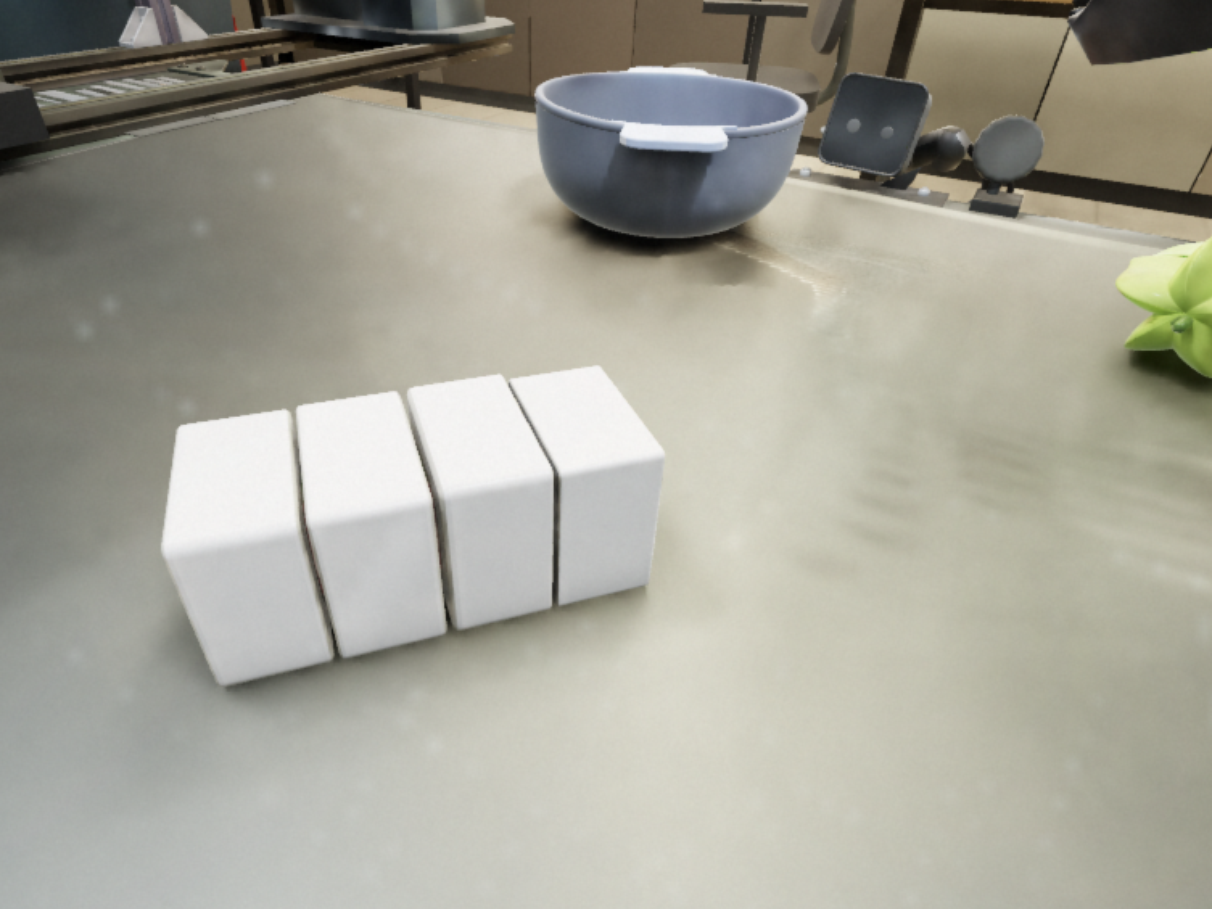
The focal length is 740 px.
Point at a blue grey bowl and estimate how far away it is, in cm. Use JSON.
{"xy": [673, 118], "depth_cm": 38.3}
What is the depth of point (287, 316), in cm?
26.5
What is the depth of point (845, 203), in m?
0.38
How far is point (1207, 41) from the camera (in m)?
0.14
